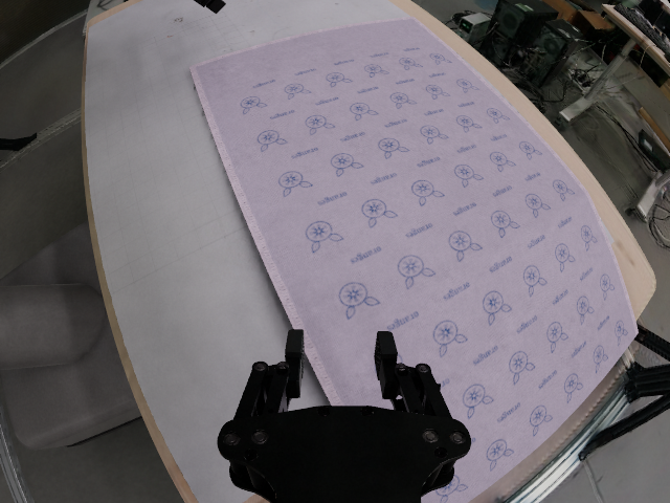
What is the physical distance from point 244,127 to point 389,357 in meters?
0.271

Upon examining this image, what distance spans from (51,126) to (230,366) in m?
1.678

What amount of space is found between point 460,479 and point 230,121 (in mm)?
400

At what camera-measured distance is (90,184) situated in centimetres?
29.1

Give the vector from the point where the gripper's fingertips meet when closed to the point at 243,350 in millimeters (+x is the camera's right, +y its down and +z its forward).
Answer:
(-73, 26, 76)

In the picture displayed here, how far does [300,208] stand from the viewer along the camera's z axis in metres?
0.281

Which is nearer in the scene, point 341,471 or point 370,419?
point 341,471

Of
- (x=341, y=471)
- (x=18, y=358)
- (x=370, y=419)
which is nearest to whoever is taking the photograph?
(x=341, y=471)

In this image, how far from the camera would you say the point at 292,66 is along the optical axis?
36.2 cm

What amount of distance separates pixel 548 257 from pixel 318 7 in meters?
0.478

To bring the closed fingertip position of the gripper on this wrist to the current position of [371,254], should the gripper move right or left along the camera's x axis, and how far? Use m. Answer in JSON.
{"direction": "right", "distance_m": 0.026}

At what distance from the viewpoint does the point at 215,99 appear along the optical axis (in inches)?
13.16

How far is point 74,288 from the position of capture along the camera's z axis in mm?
566

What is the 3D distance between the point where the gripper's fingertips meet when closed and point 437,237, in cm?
14.8

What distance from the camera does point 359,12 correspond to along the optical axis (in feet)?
1.419

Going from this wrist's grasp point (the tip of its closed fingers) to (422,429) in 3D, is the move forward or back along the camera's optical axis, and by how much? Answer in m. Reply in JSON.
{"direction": "back", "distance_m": 0.060}

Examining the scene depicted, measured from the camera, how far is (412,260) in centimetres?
26.2

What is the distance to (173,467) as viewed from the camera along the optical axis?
21.7 centimetres

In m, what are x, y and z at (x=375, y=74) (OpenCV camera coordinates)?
(0.048, -0.212, 0.363)

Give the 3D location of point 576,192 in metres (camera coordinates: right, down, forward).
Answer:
(0.269, -0.066, 0.303)

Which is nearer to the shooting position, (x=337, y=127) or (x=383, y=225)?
(x=383, y=225)

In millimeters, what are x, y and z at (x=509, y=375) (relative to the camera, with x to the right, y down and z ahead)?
(148, 105, 244)

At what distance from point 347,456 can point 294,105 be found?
33.0cm

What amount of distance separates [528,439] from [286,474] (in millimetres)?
256

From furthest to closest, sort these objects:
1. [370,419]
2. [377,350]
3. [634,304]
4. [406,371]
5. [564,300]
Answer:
[634,304] → [564,300] → [377,350] → [406,371] → [370,419]

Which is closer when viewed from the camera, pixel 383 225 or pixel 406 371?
pixel 406 371

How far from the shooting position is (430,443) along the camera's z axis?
0.100 m
